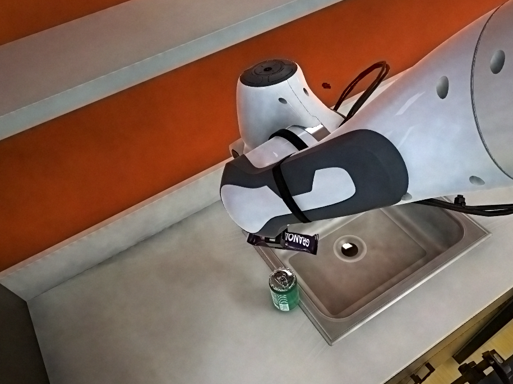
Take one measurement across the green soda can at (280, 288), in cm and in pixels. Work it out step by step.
Physical size ≈ 5.5 cm
Edge pixels: (270, 291), (297, 286)
Apparent size = sqrt((297 - 270)^2 + (291 - 286)^2) = 27 px
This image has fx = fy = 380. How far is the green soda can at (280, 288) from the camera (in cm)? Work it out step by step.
Distance from the camera = focal length * physical size / apparent size = 380 * 5.5 / 27 = 77.4 cm
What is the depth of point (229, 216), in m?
0.989
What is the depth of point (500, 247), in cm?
87.8
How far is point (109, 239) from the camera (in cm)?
90.4
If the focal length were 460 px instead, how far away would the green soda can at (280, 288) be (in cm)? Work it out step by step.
Distance from the camera = focal length * physical size / apparent size = 460 * 5.5 / 27 = 93.7 cm
